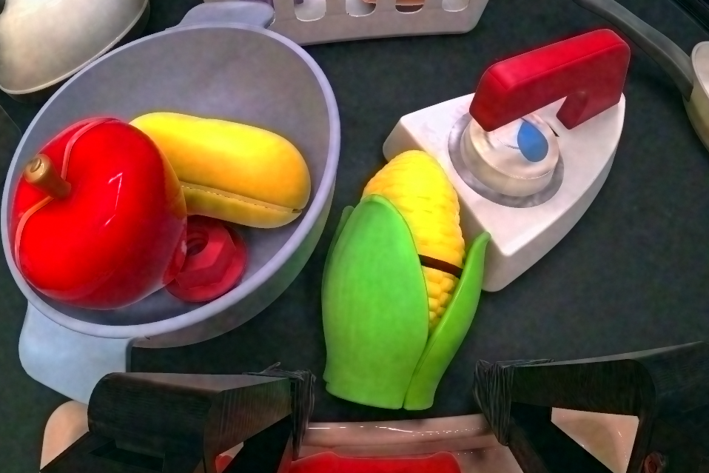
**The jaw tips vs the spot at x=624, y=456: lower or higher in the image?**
higher

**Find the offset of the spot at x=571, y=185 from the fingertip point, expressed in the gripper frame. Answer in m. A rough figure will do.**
0.07 m right, then 0.06 m up, then 0.02 m forward

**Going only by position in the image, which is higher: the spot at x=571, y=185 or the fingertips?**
the spot at x=571, y=185

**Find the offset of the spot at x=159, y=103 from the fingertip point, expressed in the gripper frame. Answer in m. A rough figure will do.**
0.10 m left, then 0.10 m up, then 0.04 m forward

